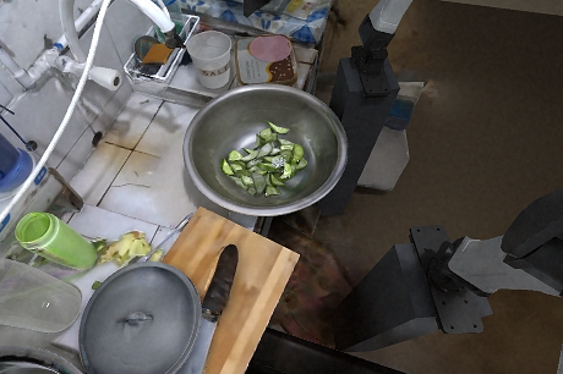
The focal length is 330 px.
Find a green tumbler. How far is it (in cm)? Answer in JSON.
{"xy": [43, 242], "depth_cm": 53.8}
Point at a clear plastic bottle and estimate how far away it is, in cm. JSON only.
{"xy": [28, 297], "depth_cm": 48.7}
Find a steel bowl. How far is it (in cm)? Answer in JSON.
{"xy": [203, 136], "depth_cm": 76.7}
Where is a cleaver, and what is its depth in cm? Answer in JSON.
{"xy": [219, 291], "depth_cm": 59.9}
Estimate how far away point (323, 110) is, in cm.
74.8
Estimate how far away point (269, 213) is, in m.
0.615
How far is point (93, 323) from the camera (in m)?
0.597
